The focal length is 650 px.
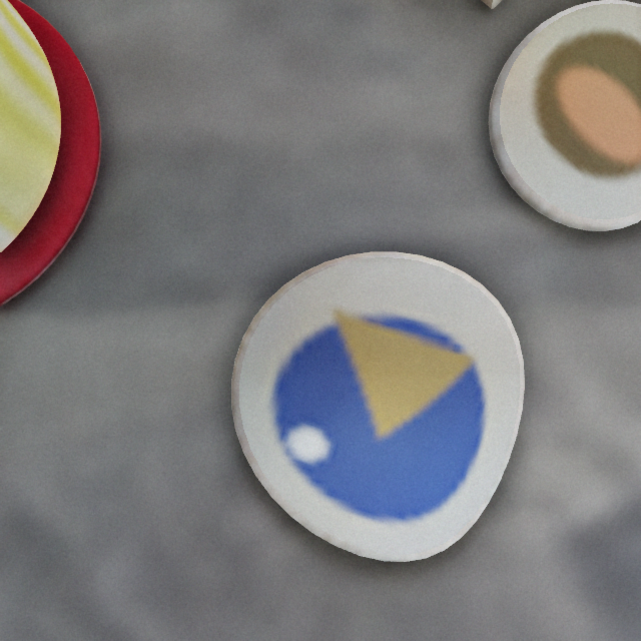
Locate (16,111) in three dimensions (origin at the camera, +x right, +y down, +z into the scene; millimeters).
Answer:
(-57, -39, 122)

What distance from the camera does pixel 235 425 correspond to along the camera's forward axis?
0.135 metres

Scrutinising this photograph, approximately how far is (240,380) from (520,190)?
76 millimetres

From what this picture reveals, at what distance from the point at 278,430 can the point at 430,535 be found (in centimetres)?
3.7

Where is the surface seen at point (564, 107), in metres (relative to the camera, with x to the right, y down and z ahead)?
(0.057, -0.050, 0.152)

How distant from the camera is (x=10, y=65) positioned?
0.119 m

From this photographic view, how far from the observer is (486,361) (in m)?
0.139

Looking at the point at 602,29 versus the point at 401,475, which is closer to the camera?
the point at 401,475

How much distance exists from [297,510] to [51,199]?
0.087 meters

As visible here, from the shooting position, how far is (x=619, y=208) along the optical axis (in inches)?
5.78

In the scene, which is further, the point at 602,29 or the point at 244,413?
the point at 602,29

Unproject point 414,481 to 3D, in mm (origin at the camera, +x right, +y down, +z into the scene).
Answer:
(19, 33, 134)

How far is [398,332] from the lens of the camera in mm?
140

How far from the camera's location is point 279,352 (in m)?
0.138

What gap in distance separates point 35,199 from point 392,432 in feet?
0.291

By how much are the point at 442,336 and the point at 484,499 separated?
0.114ft

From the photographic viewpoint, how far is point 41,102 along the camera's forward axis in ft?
0.430

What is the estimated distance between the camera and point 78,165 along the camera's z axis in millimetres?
146

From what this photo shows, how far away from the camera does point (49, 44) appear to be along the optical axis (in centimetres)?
15.2

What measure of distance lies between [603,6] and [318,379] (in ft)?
0.374
